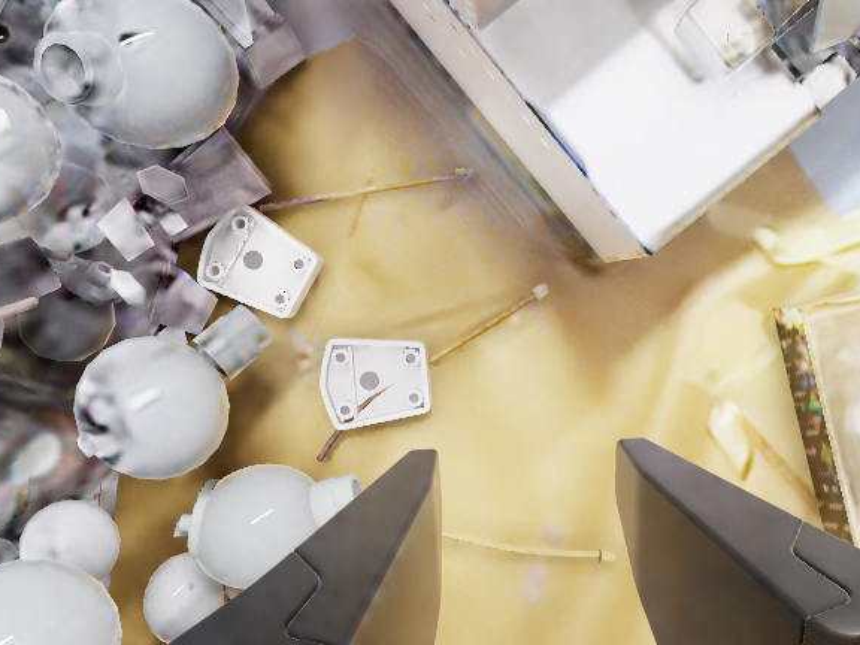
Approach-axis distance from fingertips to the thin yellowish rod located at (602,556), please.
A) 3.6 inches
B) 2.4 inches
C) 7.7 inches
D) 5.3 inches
A
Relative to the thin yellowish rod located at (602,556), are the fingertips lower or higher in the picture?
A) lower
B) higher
B
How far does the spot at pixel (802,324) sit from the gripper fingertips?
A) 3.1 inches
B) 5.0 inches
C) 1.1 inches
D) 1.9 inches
B
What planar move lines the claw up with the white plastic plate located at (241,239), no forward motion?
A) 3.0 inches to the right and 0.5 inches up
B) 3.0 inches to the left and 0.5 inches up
B
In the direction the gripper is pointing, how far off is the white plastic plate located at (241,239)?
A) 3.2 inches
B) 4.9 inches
B
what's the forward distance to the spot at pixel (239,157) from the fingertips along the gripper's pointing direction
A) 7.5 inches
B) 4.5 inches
B
